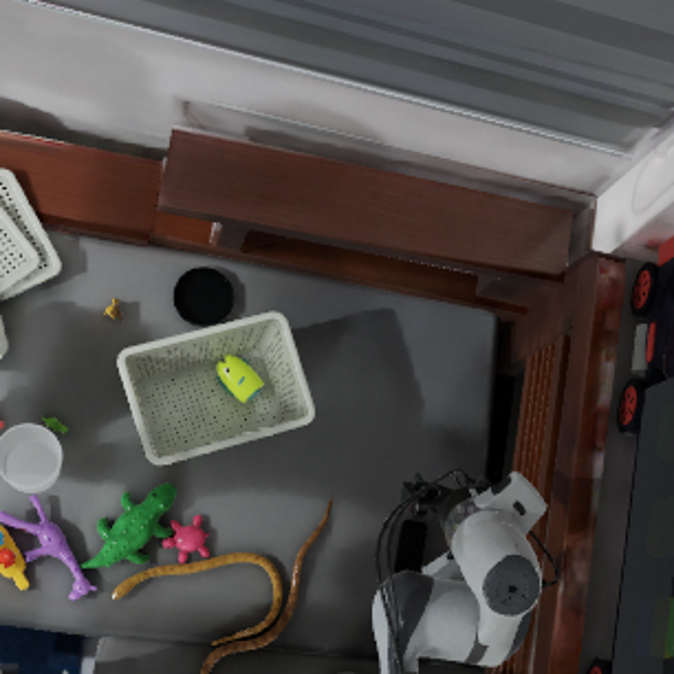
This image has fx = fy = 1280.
> Length of the straight line joining the basket lid seen at x=3, y=342 and the plastic basket seen at x=274, y=329 in cm? A rough figure will do. Tell me briefly.
Around 41 centimetres.
> does the green crocodile toy seen at x=137, y=525 sit further than 100 centimetres away from the lens
yes
> Looking at this photo, what's the depth of pixel x=247, y=249 in cm? A rough figure will do. Answer in a sentence.
It's about 214 centimetres away.
> Is the camera closer to pixel x=580, y=501 than to pixel x=269, y=503?
yes
> distance from pixel x=580, y=501 to the green crocodile toy seen at x=137, y=525 in cm? A rough figure will do. Tell me briefly.
Approximately 69 centimetres.
